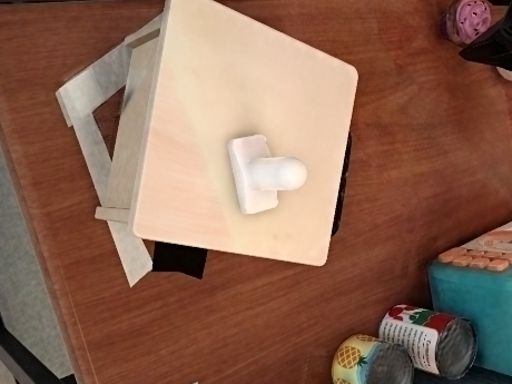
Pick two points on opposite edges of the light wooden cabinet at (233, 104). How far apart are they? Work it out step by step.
Real size ≈ 14.9 cm
Edges: (209, 249), (248, 16)
Size in pixels = √((248 − 209)² + (249 − 16)²) = 236 px
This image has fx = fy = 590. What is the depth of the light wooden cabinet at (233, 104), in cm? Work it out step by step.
Distance = focal length × real size / size in pixels = 590 × 14.9 / 236 = 37.2 cm
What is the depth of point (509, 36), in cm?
52.1
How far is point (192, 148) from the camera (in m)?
0.356
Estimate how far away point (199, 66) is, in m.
0.354
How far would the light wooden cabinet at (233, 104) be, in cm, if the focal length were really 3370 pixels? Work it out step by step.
Distance = focal length × real size / size in pixels = 3370 × 14.9 / 236 = 212.8 cm
